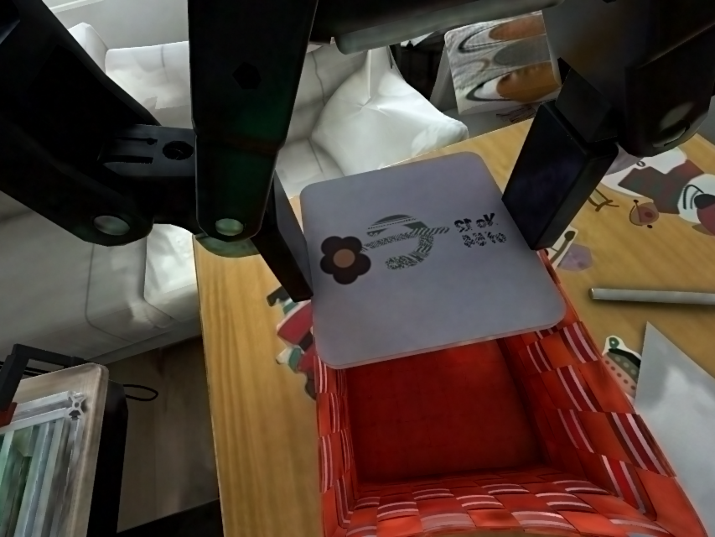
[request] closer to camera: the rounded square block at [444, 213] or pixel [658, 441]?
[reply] the rounded square block at [444, 213]
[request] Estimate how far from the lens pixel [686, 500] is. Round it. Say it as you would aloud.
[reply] twelve centimetres
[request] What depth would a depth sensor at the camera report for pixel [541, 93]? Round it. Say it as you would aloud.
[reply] one hundred six centimetres
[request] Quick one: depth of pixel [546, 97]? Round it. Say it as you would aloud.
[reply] one hundred eight centimetres
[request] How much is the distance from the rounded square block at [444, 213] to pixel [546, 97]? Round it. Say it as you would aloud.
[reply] one hundred twenty-seven centimetres
